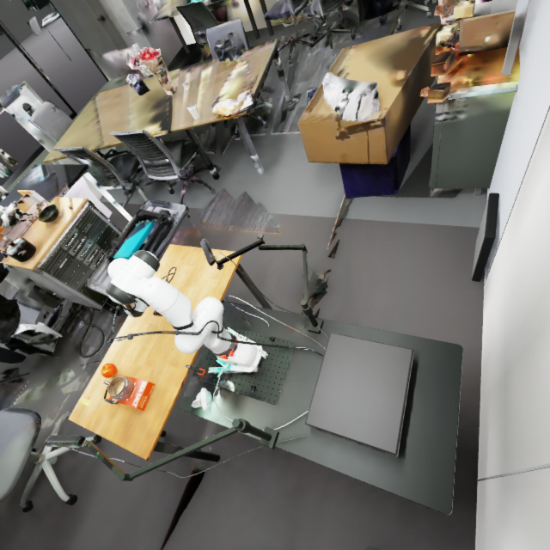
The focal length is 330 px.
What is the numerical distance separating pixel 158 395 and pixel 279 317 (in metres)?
0.737

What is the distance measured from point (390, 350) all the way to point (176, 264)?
56.52 inches

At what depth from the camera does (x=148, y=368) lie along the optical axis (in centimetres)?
180.5

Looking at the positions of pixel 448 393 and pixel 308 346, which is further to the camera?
pixel 308 346

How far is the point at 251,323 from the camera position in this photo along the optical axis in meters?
1.750

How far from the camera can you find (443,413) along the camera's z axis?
126.2 cm

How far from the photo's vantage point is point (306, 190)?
10.799 feet

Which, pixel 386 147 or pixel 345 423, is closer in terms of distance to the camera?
pixel 345 423

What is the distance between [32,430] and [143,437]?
1102mm

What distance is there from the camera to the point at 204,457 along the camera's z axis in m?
2.020

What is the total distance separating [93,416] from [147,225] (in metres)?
1.632

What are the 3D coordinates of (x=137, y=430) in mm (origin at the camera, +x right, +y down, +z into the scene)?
(-678, 767, 1628)

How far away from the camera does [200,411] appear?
157.9 centimetres

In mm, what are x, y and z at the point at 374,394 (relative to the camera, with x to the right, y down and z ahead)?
(386, 466, 1288)

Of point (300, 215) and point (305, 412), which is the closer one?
point (305, 412)

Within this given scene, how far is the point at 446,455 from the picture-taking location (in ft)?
3.913

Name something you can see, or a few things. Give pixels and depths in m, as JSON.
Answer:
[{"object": "red cracker box", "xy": [140, 391], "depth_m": 1.673}, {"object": "silver pot", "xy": [124, 396], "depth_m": 1.641}]

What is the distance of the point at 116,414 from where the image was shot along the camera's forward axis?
1714 millimetres
